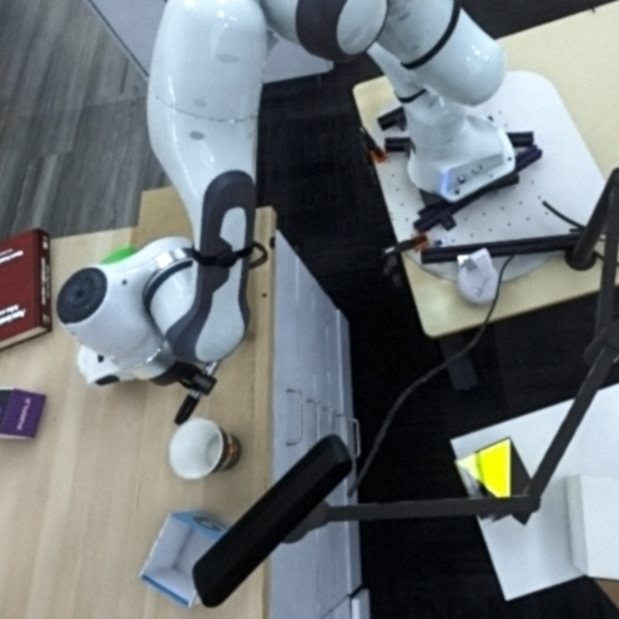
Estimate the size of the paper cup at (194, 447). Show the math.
Actual size: about 11.3 cm
Endpoints: (168, 456), (235, 436)
Size in pixels = sqrt((235 - 168)^2 + (456 - 436)^2) = 70 px
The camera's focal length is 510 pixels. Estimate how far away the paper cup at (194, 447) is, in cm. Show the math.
Depth = focal length * actual size / size in pixels = 510 * 11.3 / 70 = 82.3 cm
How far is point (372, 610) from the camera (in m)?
1.481
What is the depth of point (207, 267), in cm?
54.5
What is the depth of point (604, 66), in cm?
118.8
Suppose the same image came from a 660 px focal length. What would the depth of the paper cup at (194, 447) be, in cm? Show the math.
Depth = focal length * actual size / size in pixels = 660 * 11.3 / 70 = 106.5 cm
